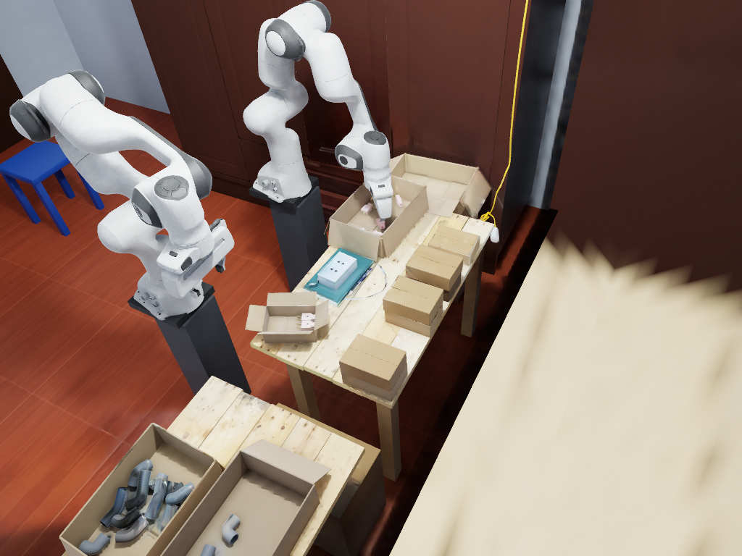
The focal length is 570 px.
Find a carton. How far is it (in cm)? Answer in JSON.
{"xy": [384, 371], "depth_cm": 142.5}
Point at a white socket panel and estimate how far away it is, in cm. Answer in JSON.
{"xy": [343, 263], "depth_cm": 178.1}
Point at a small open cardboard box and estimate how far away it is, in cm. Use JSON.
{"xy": [279, 326], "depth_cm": 168.1}
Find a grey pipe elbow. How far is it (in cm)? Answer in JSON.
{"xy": [144, 482], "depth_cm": 132.1}
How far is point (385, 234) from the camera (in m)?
1.799
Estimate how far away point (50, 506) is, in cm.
193.1
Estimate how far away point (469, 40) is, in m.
1.841
